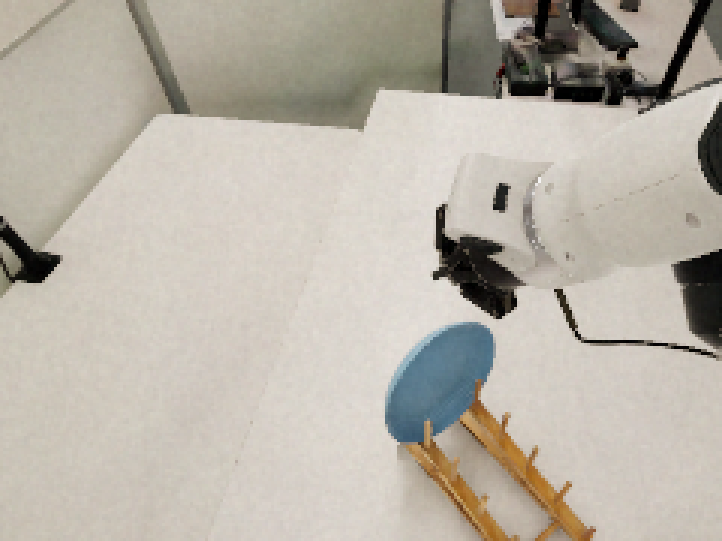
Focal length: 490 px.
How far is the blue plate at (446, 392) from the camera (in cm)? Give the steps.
Actual span ≈ 19.8 cm
Edges: (388, 429), (490, 327)
Apparent span = √((490 − 388)² + (429 − 327)²) = 144 px
Depth = focal length × actual span / apparent span = 490 × 19.8 / 144 = 67.4 cm
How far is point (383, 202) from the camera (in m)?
1.152
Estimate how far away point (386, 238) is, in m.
1.080
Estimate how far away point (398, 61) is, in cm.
182.3
